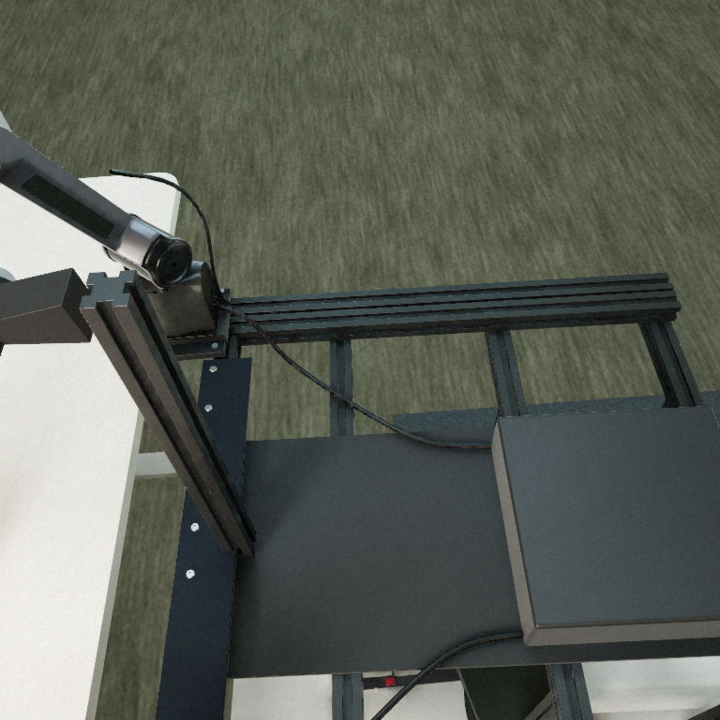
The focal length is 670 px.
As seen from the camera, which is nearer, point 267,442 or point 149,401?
point 149,401

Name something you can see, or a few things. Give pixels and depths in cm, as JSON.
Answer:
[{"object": "wire", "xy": [496, 636], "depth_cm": 67.2}]

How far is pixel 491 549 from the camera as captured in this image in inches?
28.82

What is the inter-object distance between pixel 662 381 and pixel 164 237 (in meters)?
0.656

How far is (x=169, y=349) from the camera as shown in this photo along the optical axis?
0.473 m

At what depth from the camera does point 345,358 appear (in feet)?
2.972

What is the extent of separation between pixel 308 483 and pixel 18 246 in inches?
27.11

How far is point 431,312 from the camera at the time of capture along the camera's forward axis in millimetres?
913

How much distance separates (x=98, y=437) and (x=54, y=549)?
15.3 cm

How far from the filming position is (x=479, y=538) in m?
0.740

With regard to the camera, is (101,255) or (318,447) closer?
(318,447)

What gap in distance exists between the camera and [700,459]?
2.321 ft

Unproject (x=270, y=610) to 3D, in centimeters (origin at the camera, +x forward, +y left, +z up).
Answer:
(70.5, 9.5, -26.5)

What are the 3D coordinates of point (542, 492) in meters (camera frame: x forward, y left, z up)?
(0.695, -0.190, -0.138)

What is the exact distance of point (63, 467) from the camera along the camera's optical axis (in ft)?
2.808

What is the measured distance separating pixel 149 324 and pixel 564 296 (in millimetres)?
639

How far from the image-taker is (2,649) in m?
0.725

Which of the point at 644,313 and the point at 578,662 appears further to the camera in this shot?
the point at 644,313
